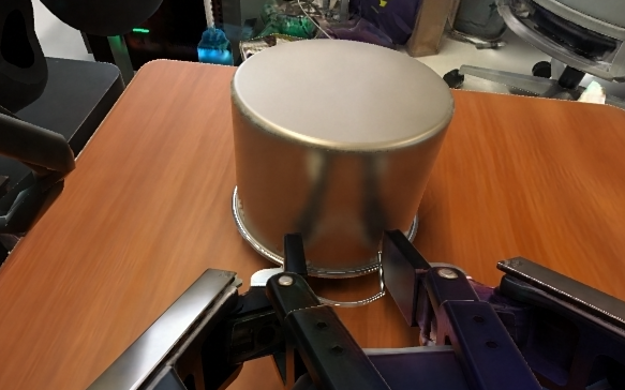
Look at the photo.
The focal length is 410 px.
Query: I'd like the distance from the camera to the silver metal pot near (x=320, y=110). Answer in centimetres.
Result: 15.3 cm
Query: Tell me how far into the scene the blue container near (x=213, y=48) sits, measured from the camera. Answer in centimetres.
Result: 141.2 cm
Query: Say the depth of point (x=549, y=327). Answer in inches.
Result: 4.9 in
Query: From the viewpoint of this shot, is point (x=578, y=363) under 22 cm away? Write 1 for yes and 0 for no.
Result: 1
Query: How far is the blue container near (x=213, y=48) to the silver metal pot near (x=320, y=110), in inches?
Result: 54.7 in
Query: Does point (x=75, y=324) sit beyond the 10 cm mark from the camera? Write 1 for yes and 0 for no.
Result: 1
